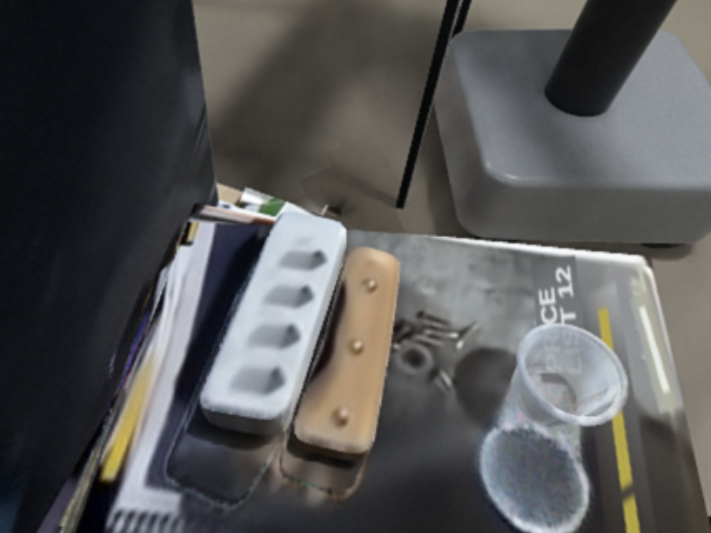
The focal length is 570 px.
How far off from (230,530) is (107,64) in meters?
0.252

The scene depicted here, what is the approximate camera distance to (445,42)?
1020mm

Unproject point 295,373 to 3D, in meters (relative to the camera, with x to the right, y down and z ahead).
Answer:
(-0.037, 0.057, 0.324)

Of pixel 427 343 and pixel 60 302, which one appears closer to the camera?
pixel 60 302

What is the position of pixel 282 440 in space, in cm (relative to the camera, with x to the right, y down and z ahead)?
(-4.6, 9.6, 33.6)

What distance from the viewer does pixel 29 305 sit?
286mm

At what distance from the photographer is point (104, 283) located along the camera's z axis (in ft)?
1.178

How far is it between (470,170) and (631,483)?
3.146 ft

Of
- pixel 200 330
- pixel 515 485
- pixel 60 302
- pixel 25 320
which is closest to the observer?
pixel 25 320

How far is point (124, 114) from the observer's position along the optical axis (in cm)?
31.0

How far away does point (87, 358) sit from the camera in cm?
37.3

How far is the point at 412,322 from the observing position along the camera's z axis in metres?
0.390

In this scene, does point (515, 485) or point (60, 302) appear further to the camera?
point (515, 485)

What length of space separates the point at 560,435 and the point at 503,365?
44mm

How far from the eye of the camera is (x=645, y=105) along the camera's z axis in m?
1.312

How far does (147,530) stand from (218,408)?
69 mm

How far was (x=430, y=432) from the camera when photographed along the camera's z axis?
35.3cm
